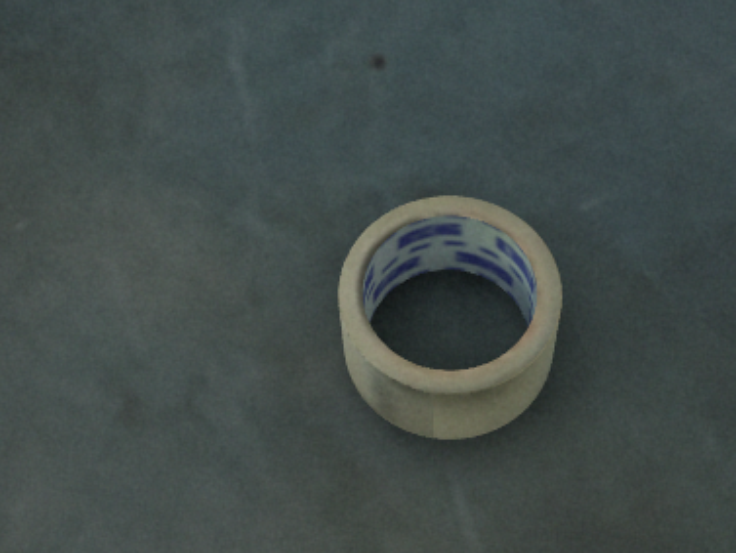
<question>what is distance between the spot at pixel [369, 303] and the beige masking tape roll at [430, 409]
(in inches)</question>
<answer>2.7in.</answer>
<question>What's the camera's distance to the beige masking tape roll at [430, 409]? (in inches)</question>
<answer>24.6in.</answer>
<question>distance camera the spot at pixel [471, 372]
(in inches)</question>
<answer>24.1in.</answer>
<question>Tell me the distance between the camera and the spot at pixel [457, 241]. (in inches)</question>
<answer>26.4in.</answer>
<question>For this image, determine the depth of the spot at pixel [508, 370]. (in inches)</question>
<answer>24.1in.</answer>
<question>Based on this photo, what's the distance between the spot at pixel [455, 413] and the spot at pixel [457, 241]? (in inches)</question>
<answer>3.5in.</answer>
